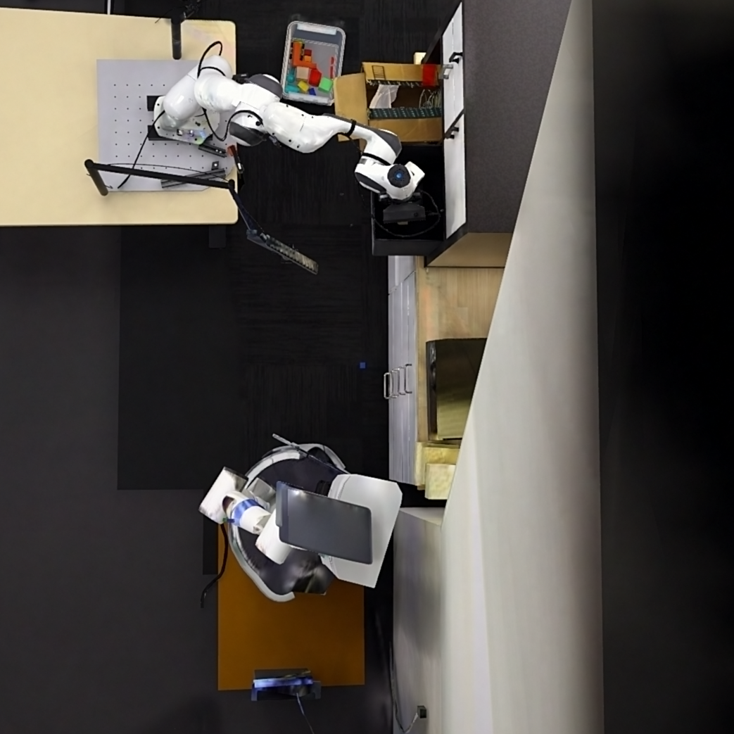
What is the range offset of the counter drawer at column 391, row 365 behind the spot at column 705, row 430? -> 2.55 metres.
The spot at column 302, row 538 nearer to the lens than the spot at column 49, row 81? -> Yes.
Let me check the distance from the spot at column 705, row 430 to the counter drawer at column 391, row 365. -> 2.62 metres.
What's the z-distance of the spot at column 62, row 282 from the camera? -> 4.94 metres.
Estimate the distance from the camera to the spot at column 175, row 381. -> 4.97 metres.
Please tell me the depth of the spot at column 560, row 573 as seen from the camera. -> 2.55 metres.
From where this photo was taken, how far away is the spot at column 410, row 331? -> 4.37 metres.
